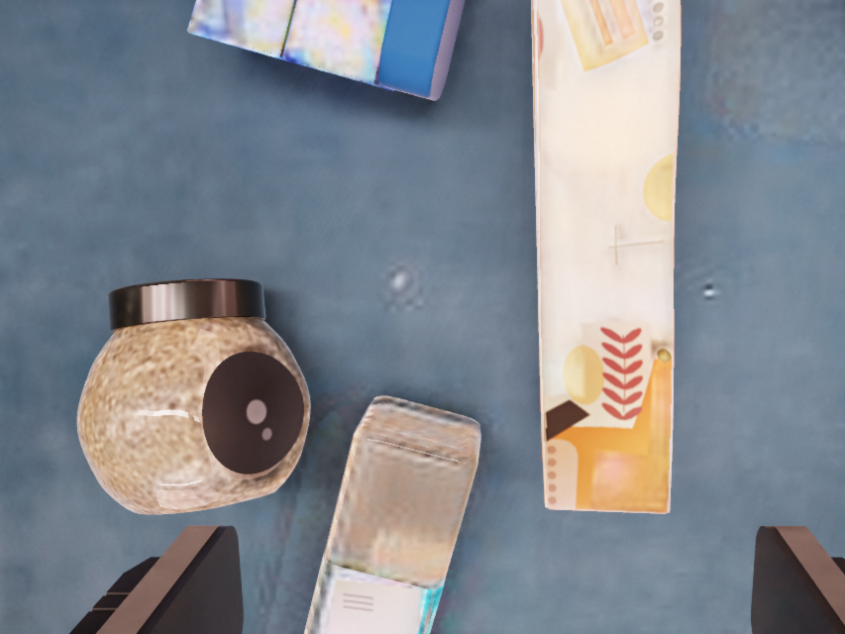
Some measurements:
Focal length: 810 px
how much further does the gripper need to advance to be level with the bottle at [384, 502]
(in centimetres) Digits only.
21.1
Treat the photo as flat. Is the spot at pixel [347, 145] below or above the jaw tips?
above
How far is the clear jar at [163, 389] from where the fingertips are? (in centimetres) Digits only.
22.2
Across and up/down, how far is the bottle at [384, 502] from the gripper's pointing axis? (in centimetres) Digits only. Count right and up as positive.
-5.3, -8.6
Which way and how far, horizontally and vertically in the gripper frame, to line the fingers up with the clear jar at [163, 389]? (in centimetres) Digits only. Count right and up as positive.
-13.3, -2.3
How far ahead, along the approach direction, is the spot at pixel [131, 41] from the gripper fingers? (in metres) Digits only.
0.263
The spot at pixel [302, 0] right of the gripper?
no
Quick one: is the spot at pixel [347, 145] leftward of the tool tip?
yes
